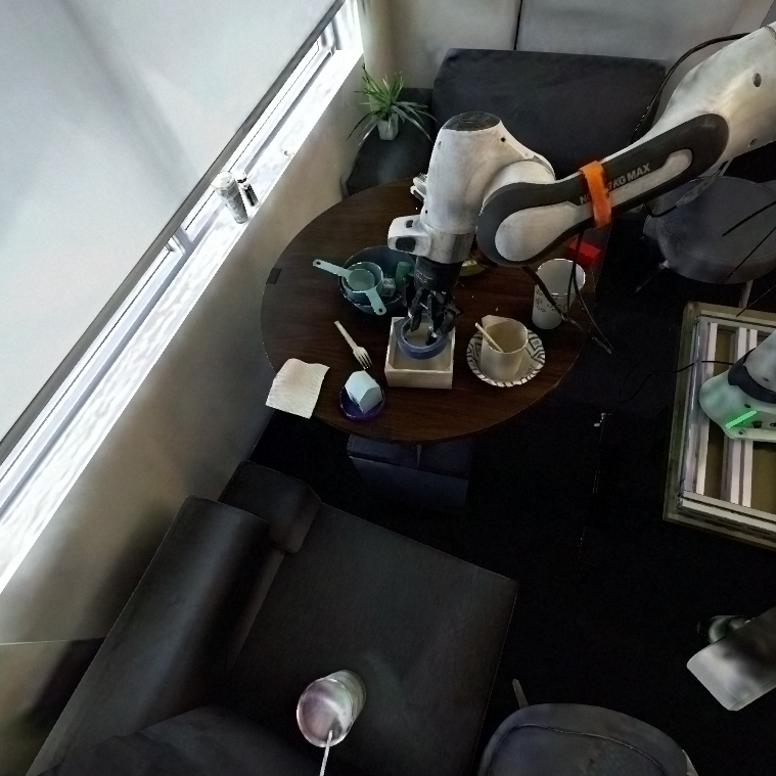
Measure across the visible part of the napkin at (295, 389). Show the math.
Actual size ≈ 11.7 cm
Edge pixels: (288, 411), (305, 362)
Size in pixels = √((305 − 288)² + (411 − 362)²) = 52 px
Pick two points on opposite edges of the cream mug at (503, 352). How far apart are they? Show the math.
Actual size ≈ 12.1 cm
Edge pixels: (503, 380), (505, 318)
Size in pixels = √((505 − 503)² + (380 − 318)²) = 62 px
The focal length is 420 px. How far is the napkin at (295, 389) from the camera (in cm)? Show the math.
Depth = focal length × actual size / size in pixels = 420 × 11.7 / 52 = 94.5 cm
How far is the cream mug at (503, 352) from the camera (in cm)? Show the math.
Depth = focal length × actual size / size in pixels = 420 × 12.1 / 62 = 82.0 cm
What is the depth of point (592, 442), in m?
1.80
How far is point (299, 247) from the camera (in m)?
1.09
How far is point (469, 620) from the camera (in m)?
1.31
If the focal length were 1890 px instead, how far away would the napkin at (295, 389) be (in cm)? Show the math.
Depth = focal length × actual size / size in pixels = 1890 × 11.7 / 52 = 425.2 cm
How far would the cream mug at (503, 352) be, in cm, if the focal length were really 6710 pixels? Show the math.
Depth = focal length × actual size / size in pixels = 6710 × 12.1 / 62 = 1309.5 cm
